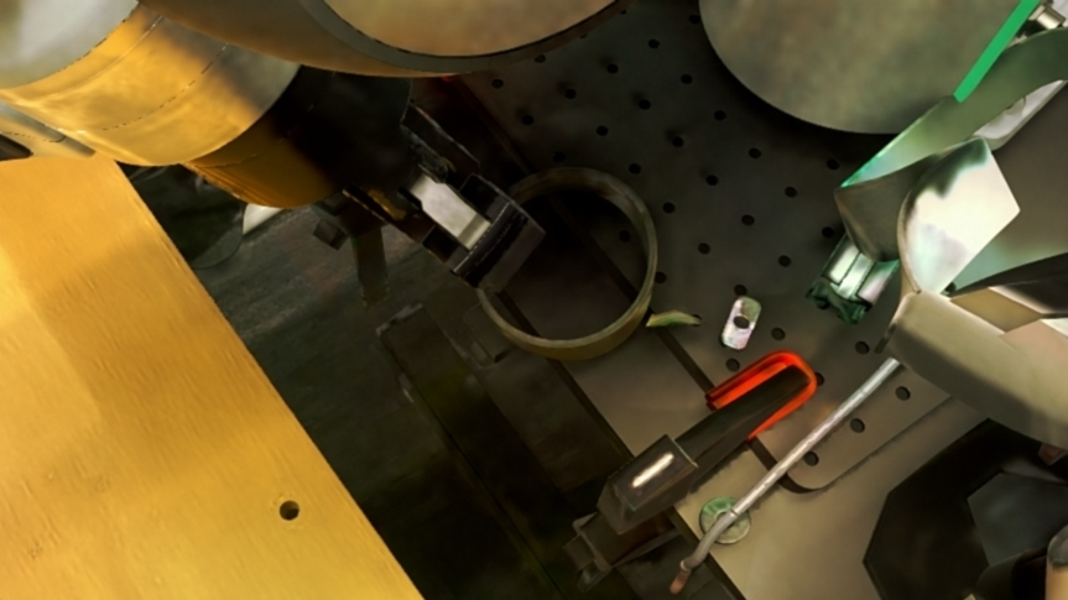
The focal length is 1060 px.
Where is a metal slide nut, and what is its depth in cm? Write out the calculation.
Pixel: (746, 312)
Edges: (728, 350), (751, 298)
Apparent size = √((751 - 728)² + (350 - 298)²) = 57 px
Real size ≈ 2.6 cm
Depth = focal length · real size / apparent size = 1060 · 2.6 / 57 = 48.4 cm
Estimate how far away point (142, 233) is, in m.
0.49
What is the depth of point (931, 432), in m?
0.46
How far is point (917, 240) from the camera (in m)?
0.34
